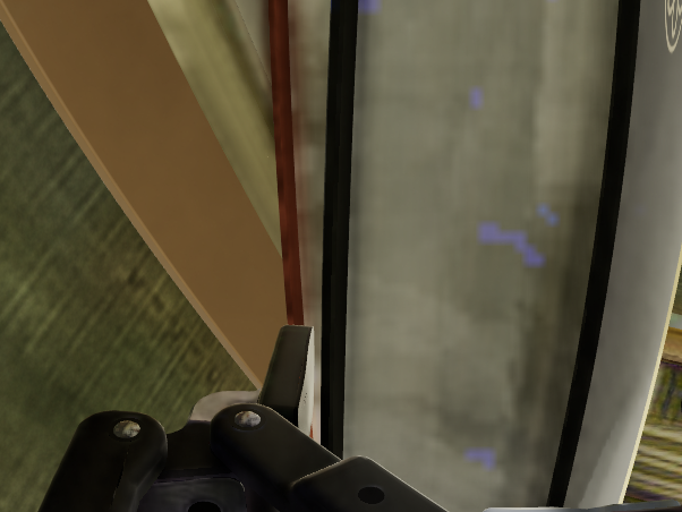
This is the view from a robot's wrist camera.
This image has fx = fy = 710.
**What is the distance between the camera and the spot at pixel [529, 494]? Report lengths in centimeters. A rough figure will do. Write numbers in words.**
Eleven centimetres.

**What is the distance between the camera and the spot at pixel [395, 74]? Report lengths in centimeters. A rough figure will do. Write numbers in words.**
Ten centimetres.

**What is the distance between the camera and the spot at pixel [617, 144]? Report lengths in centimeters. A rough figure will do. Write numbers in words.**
Eight centimetres.

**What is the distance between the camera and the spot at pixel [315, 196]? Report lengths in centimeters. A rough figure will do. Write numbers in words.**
Seventeen centimetres.

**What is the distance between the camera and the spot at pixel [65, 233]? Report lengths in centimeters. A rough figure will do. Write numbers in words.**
Sixty-five centimetres.

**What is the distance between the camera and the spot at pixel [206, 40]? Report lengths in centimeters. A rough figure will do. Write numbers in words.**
Fifteen centimetres.

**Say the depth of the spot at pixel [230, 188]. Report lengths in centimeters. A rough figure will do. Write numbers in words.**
Fifty-five centimetres.

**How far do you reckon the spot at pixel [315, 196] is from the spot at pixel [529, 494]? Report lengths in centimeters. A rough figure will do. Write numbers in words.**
Nine centimetres.

